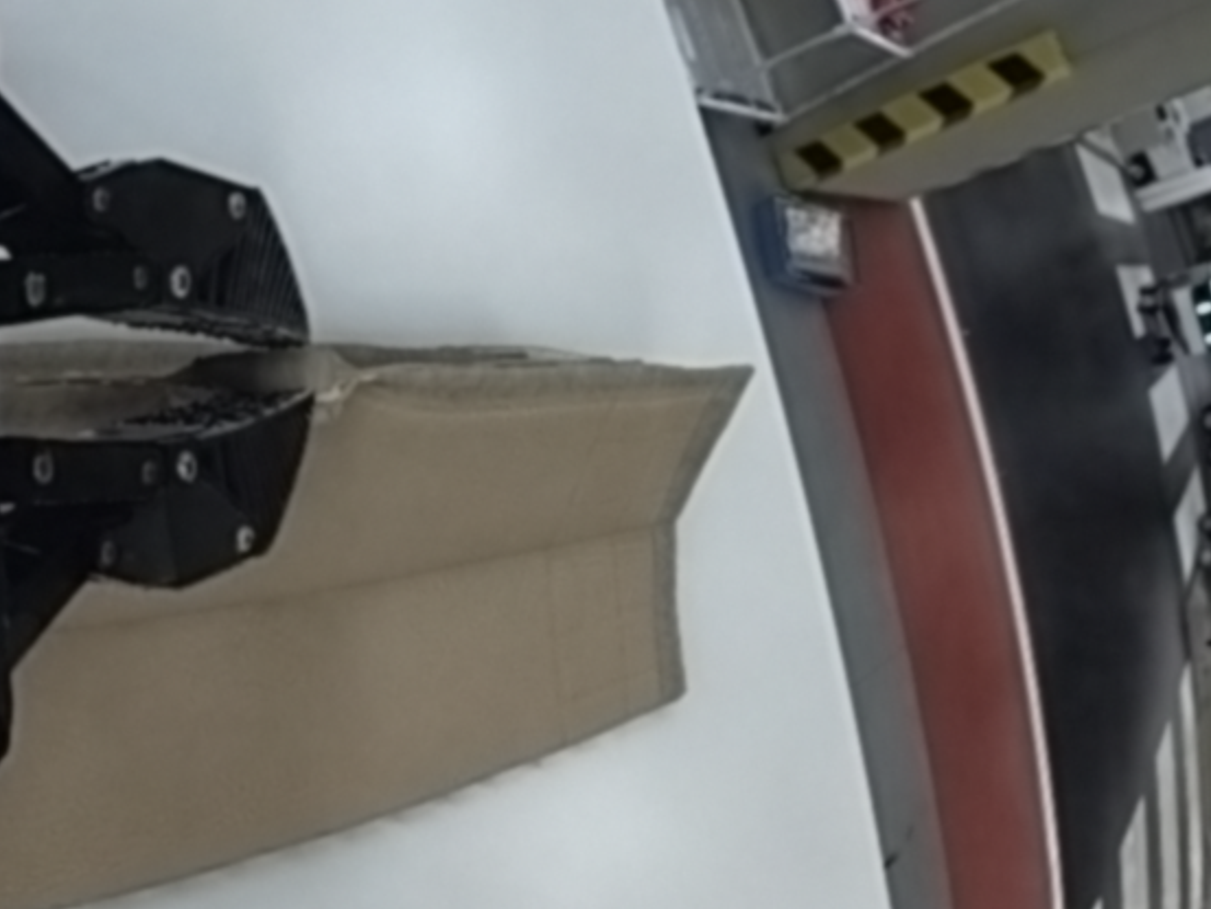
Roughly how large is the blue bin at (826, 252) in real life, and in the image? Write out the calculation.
Real size ≈ 23.6 cm
Edges: (801, 199), (815, 293)
Size in the image = √((815 − 801)² + (293 − 199)²) = 95 px
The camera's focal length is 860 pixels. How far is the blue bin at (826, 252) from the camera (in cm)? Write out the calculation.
Depth = focal length × real size / size in the image = 860 × 23.6 / 95 = 213.6 cm
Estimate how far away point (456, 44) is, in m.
0.378
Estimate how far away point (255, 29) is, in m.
0.305
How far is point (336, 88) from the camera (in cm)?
32.7
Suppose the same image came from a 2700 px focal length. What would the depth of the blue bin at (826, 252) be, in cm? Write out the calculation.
Depth = focal length × real size / size in the image = 2700 × 23.6 / 95 = 670.7 cm
